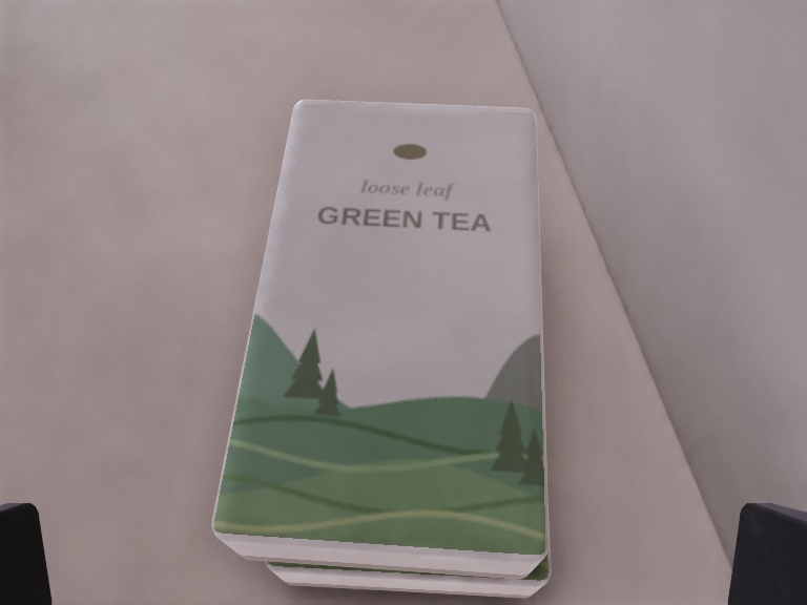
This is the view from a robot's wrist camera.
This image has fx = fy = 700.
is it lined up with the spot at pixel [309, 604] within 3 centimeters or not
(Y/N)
N.
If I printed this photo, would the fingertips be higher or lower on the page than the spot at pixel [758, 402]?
Lower.
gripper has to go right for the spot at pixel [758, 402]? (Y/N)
Y.
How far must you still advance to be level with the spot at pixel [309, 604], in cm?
6.6
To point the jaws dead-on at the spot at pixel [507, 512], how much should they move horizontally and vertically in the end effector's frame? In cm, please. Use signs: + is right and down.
[+1.9, +1.7]
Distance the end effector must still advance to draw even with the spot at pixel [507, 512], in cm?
3.6
